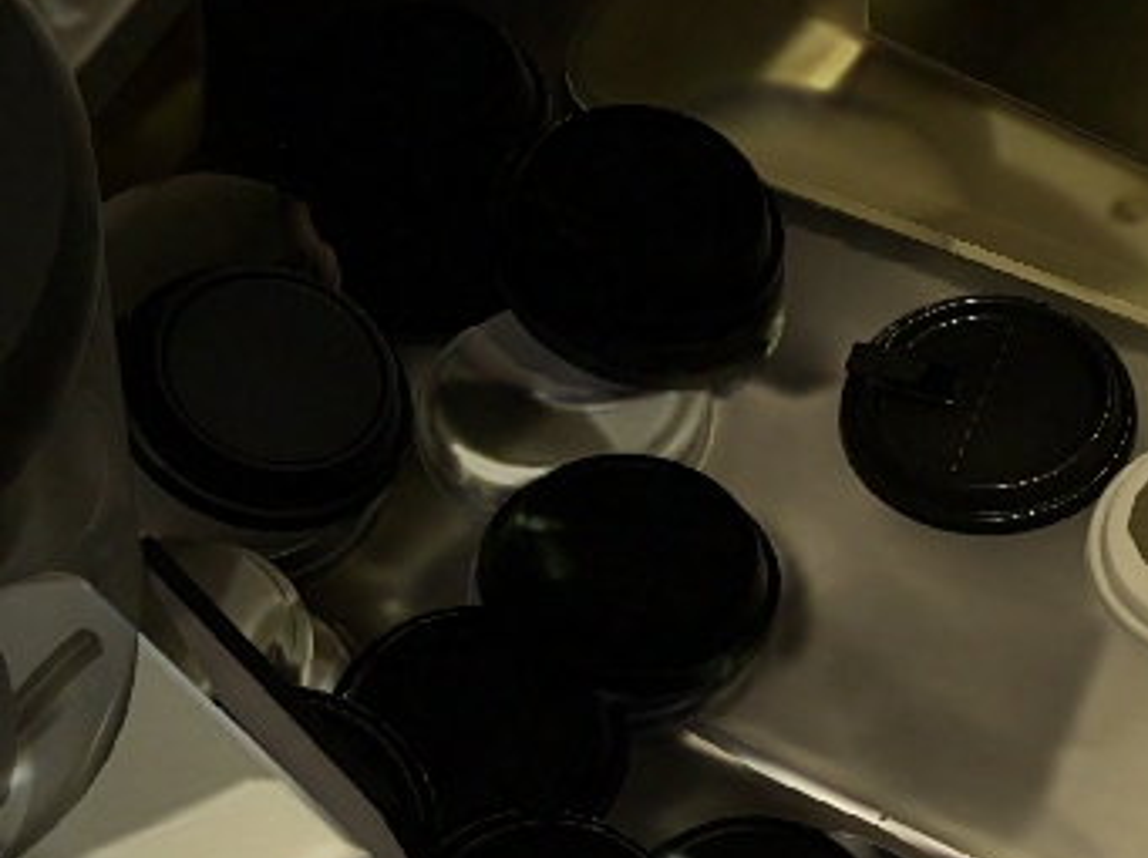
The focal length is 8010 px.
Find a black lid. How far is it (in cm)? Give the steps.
Location: (671, 264)
Endpoints: (488, 222), (784, 222)
Apparent size = 784 - 488 = 296 px
Actual size ≈ 9.1 cm
Distance from the camera = focal length · actual size / apparent size = 8010 · 9.1 / 296 = 246.3 cm
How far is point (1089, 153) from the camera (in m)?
2.474
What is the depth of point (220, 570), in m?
2.343
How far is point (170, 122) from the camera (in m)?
2.465
